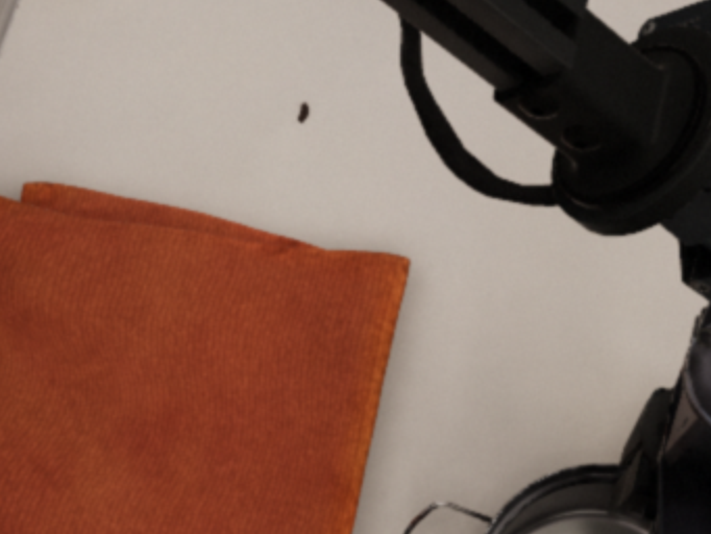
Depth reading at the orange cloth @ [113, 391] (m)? about 0.565 m
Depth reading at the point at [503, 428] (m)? about 0.593 m
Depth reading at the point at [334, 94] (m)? about 0.639 m
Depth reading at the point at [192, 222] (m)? about 0.605 m
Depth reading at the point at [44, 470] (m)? about 0.551 m
